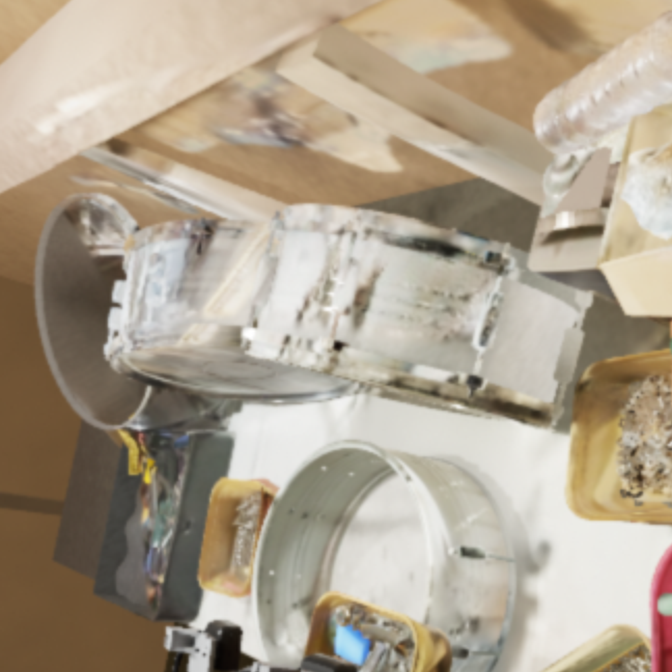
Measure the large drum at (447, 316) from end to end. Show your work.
Actual size ≈ 33.6 cm
Edges: (257, 267), (578, 351)
Size in the image = √((578 - 257)² + (351 - 267)²) = 332 px
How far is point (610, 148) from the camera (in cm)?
68.6
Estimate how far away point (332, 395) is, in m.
1.309
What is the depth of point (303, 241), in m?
0.825
